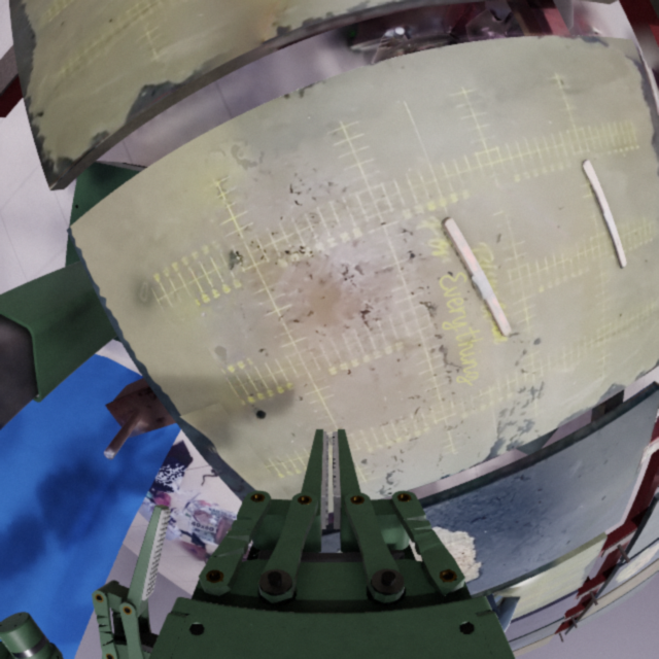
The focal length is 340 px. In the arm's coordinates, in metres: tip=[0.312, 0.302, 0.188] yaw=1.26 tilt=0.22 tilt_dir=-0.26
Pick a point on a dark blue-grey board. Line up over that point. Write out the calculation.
Dark blue-grey board: pixel (514, 510)
Where the gripper would land: (329, 370)
Gap right in the picture ≈ 0.275 m
Gap up in the picture ≈ -0.251 m
Picture right, in the arm's axes = (cos(yaw), sin(yaw)) = (cos(1.26), sin(1.26)) = (0.306, 0.952)
Picture up, in the arm's axes = (-sin(yaw), cos(yaw)) = (-0.952, 0.306)
Move = gap right × picture right + gap up × picture up = 0.275 × (0.306, 0.952) + (-0.251) × (-0.952, 0.306) = (0.323, 0.185) m
Goal = tip + move = (0.312, 0.302) + (0.323, 0.185) = (0.635, 0.487) m
Distance to move = √(0.323² + 0.185²) = 0.372 m
Already lined up (within 0.02 m)? 0.372 ≥ 0.02, so no
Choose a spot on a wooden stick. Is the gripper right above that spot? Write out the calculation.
Wooden stick: pixel (481, 287)
Where the gripper would land: (329, 370)
Gap right in the picture ≈ 0.129 m
Gap up in the picture ≈ 0.079 m
Picture right, in the arm's axes = (cos(yaw), sin(yaw)) = (cos(1.26), sin(1.26)) = (0.306, 0.952)
Picture up, in the arm's axes = (-sin(yaw), cos(yaw)) = (-0.952, 0.306)
Move = gap right × picture right + gap up × picture up = 0.129 × (0.306, 0.952) + 0.079 × (-0.952, 0.306) = (-0.036, 0.147) m
Goal = tip + move = (0.312, 0.302) + (-0.036, 0.147) = (0.276, 0.449) m
Distance to move = √((-0.036)² + 0.147²) = 0.151 m
Lined up (within 0.02 m)? 0.151 ≥ 0.02, so no
